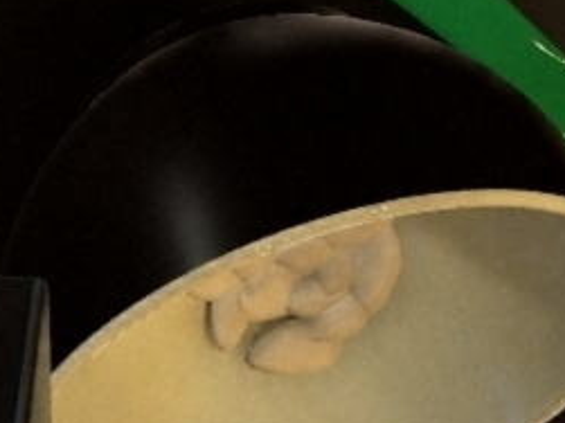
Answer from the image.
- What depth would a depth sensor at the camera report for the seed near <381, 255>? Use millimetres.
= 367
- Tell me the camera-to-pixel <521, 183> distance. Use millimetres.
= 286
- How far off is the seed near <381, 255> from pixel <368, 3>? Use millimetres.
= 50
